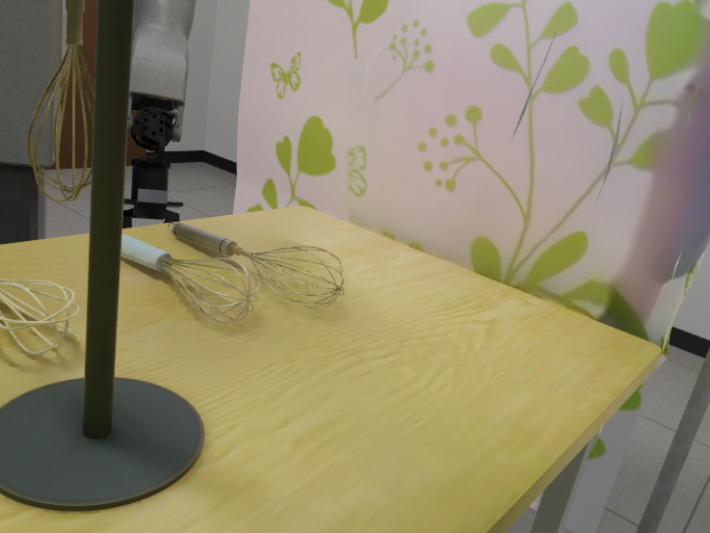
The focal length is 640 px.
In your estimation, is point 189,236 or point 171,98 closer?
point 189,236

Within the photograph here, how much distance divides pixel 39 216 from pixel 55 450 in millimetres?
723

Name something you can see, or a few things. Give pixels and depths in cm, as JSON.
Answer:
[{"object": "blue handled whisk", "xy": [146, 255], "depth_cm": 69.6}, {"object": "dark grey utensil rack", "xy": [41, 450], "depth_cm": 40.6}, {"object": "large steel whisk", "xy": [217, 241], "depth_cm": 77.2}]

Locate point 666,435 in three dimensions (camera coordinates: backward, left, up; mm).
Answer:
(-2059, -1003, -543)

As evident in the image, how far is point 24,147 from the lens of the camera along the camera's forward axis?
93.1 cm

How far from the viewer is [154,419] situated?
0.456 meters

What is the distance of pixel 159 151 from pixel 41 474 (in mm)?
707

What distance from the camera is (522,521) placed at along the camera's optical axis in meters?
1.549

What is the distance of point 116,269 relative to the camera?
390mm

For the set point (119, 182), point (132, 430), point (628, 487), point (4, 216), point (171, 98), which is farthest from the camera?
point (628, 487)

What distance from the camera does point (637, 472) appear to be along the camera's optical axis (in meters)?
1.830

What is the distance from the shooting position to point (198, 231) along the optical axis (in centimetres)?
79.7

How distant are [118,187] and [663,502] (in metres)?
0.814

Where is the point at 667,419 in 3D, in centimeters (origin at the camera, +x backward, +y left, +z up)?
(-215.7, -105.5, -51.7)

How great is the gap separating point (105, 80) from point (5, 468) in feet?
0.784

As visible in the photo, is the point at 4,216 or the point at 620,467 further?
the point at 620,467

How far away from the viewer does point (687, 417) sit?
32.07 inches

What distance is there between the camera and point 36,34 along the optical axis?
882 millimetres
